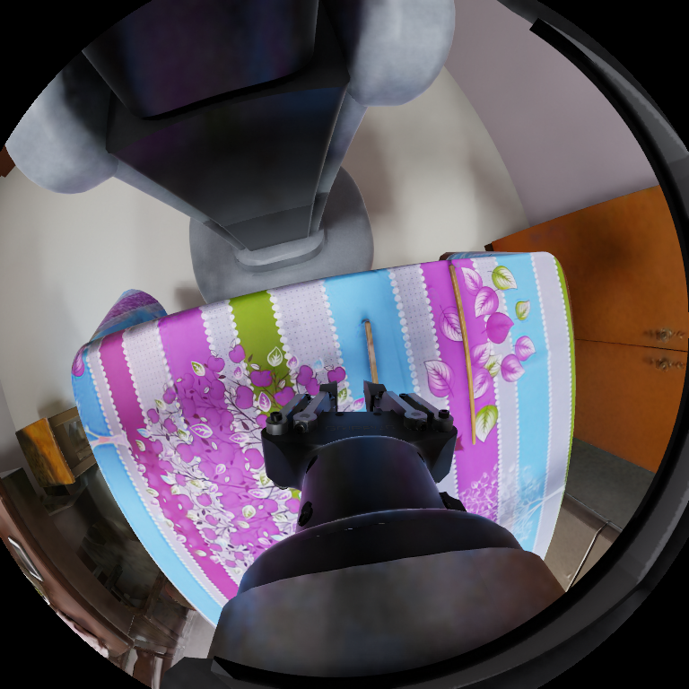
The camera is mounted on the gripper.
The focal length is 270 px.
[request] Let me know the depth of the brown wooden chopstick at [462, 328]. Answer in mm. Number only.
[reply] 303
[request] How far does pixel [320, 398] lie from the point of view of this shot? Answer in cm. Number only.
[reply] 14.3
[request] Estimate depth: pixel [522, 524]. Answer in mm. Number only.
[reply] 359
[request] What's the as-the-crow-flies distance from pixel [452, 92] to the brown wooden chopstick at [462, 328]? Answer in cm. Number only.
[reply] 160.6
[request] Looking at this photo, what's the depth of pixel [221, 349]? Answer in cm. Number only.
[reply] 27.5
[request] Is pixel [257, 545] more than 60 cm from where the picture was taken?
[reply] no
